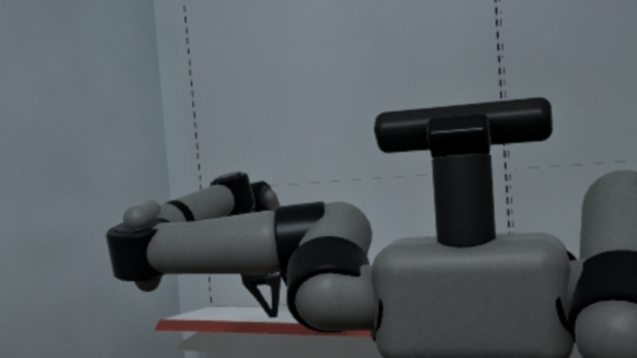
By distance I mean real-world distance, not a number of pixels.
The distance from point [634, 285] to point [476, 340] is 6.2 inches.
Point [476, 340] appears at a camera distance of 35.1 inches.
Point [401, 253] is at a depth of 36.0 inches.
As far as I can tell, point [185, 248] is 41.6 inches from the camera.
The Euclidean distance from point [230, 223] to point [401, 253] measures 9.6 inches.
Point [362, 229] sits 40.7 inches from the camera.
